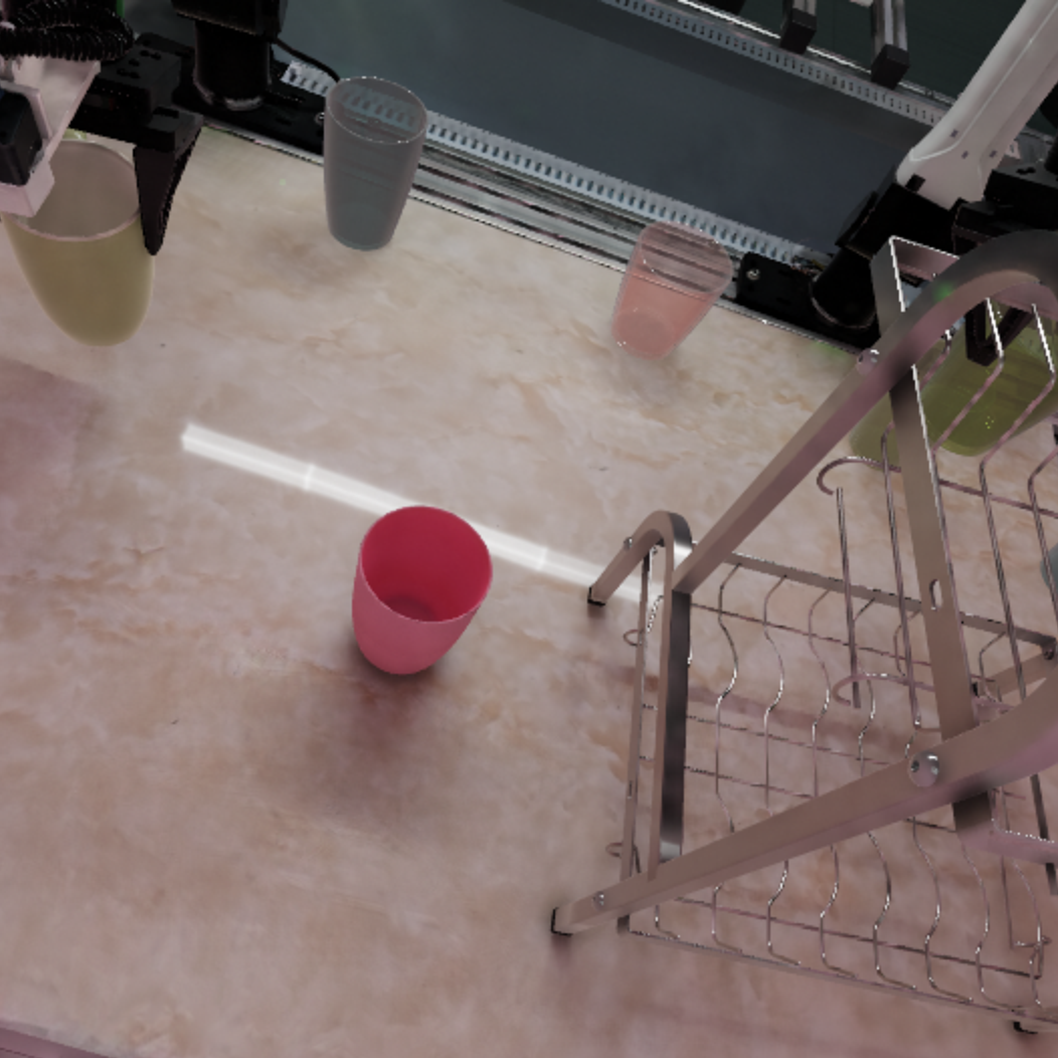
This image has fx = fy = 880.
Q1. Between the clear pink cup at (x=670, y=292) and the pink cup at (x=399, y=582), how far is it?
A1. 32.5 cm.

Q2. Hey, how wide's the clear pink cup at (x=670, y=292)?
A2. 7.6 cm.

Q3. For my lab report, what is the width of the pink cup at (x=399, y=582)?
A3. 8.0 cm.

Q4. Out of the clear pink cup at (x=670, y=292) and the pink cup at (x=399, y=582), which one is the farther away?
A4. The clear pink cup.

